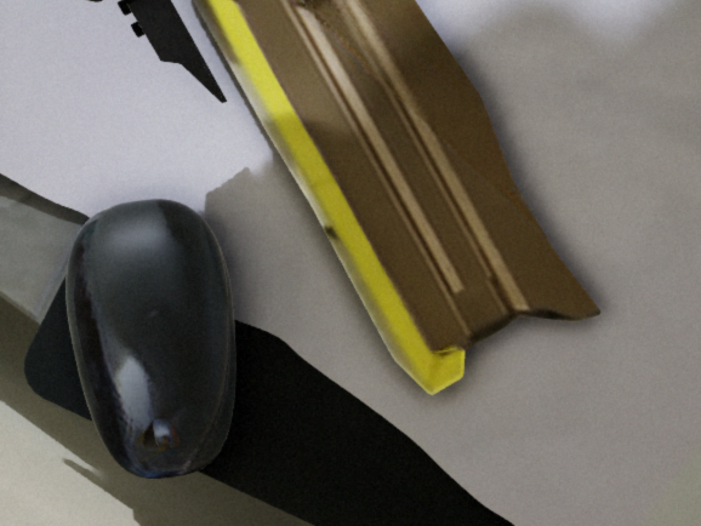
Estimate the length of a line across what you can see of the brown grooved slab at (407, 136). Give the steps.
Real size ≈ 7.7 cm
Endpoints: (304, 194), (480, 96)
Apparent size = √((480 − 304)² + (194 − 96)²) = 201 px
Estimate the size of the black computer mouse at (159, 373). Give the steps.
Real size ≈ 10.2 cm
Endpoints: (134, 201), (174, 477)
Apparent size = √((174 − 134)² + (477 − 201)²) = 279 px
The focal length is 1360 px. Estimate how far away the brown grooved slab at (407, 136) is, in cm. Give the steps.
Distance from the camera = focal length × real size / apparent size = 1360 × 7.7 / 201 = 52.1 cm
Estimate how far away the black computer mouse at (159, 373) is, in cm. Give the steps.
Distance from the camera = focal length × real size / apparent size = 1360 × 10.2 / 279 = 49.7 cm
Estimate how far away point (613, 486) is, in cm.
51.0
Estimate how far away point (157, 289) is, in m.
0.483
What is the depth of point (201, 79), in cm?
48.4
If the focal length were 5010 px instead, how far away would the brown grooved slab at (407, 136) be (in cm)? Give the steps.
Distance from the camera = focal length × real size / apparent size = 5010 × 7.7 / 201 = 191.9 cm
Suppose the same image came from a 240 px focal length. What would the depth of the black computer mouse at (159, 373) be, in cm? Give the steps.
Distance from the camera = focal length × real size / apparent size = 240 × 10.2 / 279 = 8.8 cm
